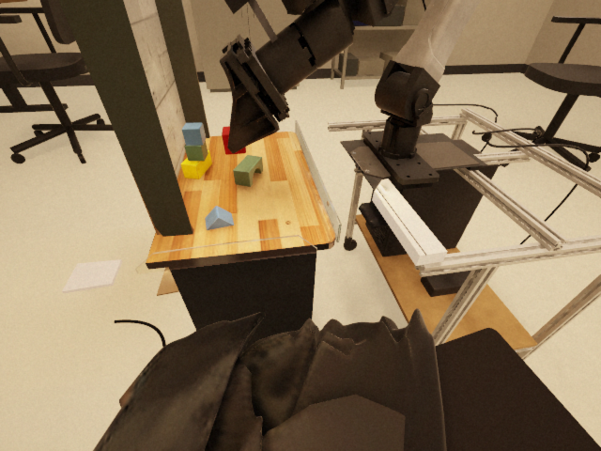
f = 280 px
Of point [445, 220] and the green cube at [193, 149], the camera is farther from point [445, 220].
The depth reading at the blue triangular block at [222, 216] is 0.402 m.
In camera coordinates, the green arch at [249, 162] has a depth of 0.496 m.
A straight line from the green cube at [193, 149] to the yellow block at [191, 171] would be 0.038 m long.
